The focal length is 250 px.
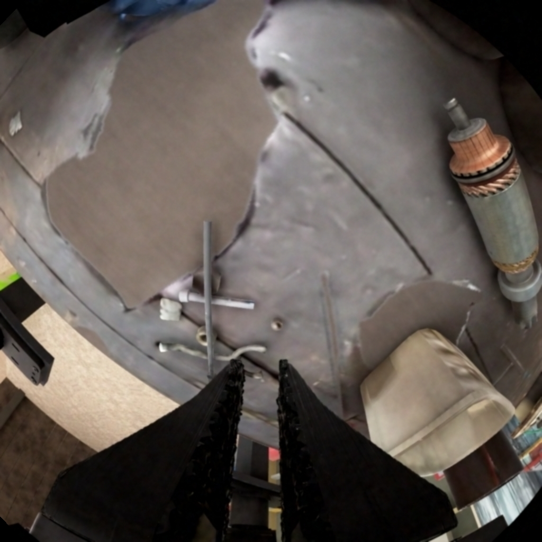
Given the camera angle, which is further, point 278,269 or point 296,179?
point 278,269

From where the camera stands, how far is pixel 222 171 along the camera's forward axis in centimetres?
13.1

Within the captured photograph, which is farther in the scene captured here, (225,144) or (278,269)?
(278,269)

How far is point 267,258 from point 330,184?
57 mm

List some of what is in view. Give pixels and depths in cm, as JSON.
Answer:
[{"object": "dirty beige plastic tub", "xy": [444, 417], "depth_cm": 10.2}, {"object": "small off-white block", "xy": [172, 311], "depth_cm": 16.4}, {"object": "bolt", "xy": [223, 300], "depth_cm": 15.7}]

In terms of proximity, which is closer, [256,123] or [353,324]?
[256,123]

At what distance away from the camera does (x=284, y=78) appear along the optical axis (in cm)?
10.9

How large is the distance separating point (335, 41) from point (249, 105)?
0.066 metres

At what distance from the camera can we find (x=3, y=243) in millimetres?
145

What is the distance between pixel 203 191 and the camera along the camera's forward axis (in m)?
0.135

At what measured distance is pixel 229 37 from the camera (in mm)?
98

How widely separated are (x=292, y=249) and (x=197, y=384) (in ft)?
0.470

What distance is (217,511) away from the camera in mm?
51

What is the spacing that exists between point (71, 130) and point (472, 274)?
1.028ft

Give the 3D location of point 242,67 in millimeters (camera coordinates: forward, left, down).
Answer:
(107, 16, -112)

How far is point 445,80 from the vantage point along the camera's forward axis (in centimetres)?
10.1

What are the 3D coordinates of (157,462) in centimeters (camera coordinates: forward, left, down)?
(3.1, 1.9, 3.2)

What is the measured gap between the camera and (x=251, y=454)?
35.3 centimetres
